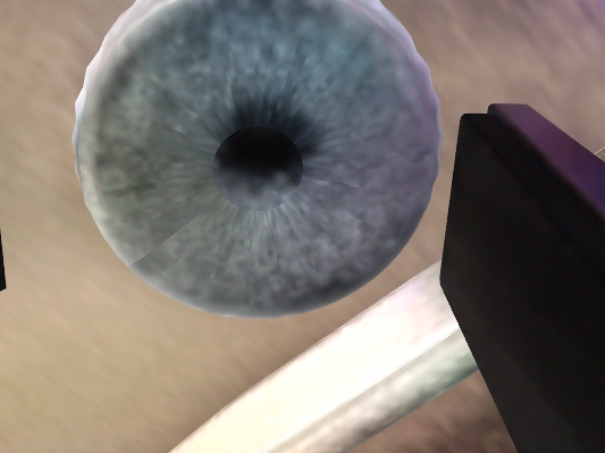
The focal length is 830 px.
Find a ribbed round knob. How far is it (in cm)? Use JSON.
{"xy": [300, 148], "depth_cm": 9.0}
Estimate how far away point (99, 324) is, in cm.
13.1
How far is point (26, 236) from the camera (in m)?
0.12
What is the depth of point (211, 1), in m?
0.08
